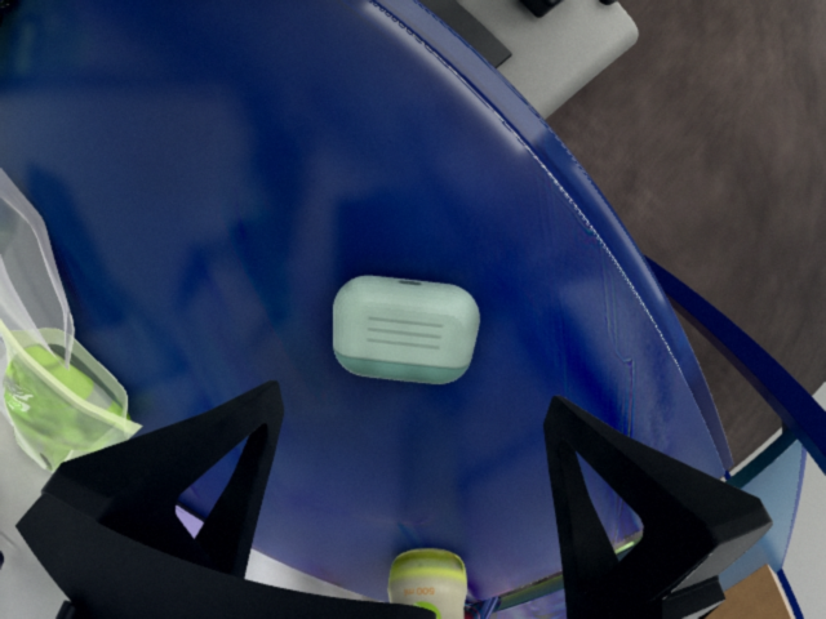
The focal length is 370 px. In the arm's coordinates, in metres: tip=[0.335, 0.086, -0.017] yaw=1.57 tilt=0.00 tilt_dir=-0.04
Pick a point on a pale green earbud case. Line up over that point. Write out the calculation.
Pale green earbud case: pixel (399, 311)
Where the gripper would land: (417, 347)
Error right in the picture ≈ -0.007 m
Error up in the picture ≈ 0.016 m
Picture right, in the arm's axes = (cos(yaw), sin(yaw)) = (cos(1.57), sin(1.57)) = (0.001, 1.000)
Picture up, in the arm's axes = (-sin(yaw), cos(yaw)) = (-1.000, 0.001)
Move = error right × picture right + error up × picture up = -0.007 × (0.001, 1.000) + 0.016 × (-1.000, 0.001) = (-0.016, -0.007) m
New position = tip + move = (0.335, 0.086) + (-0.016, -0.007) = (0.319, 0.079) m
Distance to move = √((-0.016)² + (-0.007)²) = 0.017 m
Lined up to begin with (within 0.02 m)? 0.017 < 0.02, so yes
